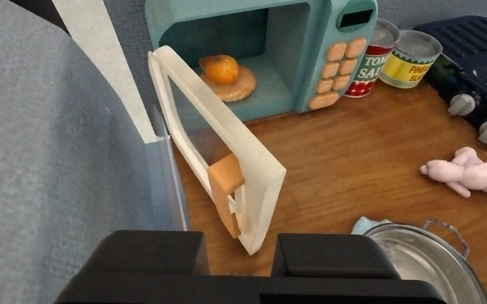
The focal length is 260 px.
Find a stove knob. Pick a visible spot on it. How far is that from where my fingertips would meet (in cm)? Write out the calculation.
Where the fingertips would meet: at (241, 279), depth ≈ 15.2 cm
Stove knob: at (460, 108), depth ≈ 34.1 cm
Ahead = object depth − fingertip depth = 34.1 − 15.2 = 18.9 cm
Right of the fingertips ≈ 28.5 cm
Down from the fingertips ≈ -13.1 cm
Straight-line distance = √(ahead² + right² + down²) = √(18.9² + 28.5² + (-13.1)²) = 36.6 cm
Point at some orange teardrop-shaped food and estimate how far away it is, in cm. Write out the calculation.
Position in the image: (228, 70)
Edges: (202, 69), (238, 69)
Size in the image = 238 − 202 = 36 px
Physical size ≈ 4.5 cm
Distance from the camera = focal length × physical size ÷ size in the image = 260 × 4.5 ÷ 36 = 32.5 cm
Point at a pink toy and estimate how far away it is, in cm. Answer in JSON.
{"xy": [476, 176], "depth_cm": 27.3}
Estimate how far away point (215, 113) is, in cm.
14.9
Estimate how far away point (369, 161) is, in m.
0.31
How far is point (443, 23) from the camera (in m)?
0.42
